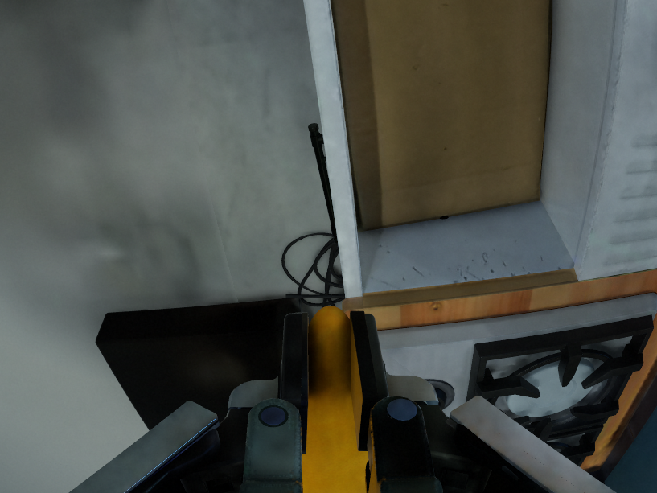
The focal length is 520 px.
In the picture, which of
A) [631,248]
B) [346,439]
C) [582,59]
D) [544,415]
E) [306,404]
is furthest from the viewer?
[544,415]

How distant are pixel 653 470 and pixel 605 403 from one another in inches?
3.00

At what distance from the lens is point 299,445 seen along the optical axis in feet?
0.348

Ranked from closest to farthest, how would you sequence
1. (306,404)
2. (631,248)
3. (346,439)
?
1. (306,404)
2. (346,439)
3. (631,248)

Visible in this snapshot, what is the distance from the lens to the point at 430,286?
0.342m

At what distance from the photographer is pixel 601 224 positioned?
297mm

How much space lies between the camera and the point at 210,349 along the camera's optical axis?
3.648 feet

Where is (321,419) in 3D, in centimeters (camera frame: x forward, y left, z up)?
(15.3, 0.2, -5.3)

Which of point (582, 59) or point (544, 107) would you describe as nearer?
point (582, 59)

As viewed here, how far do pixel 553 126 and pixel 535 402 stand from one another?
0.215m

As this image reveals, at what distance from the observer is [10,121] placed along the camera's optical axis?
84.8cm

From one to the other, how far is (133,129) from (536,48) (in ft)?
2.427

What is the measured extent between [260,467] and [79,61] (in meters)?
0.871

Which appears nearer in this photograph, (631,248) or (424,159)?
(631,248)

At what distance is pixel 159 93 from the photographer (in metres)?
0.827

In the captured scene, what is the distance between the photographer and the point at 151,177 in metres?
0.937

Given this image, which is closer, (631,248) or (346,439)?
(346,439)

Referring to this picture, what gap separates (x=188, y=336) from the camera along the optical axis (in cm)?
109.0

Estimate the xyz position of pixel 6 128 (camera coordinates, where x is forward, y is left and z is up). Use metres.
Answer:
(0.856, 0.621, 0.218)

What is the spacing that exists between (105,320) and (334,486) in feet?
3.672

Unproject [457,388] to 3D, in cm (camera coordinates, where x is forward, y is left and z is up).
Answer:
(37.6, -9.7, -10.7)

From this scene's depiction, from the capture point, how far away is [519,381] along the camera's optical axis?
0.347m

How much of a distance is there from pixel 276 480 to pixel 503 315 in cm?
28.3
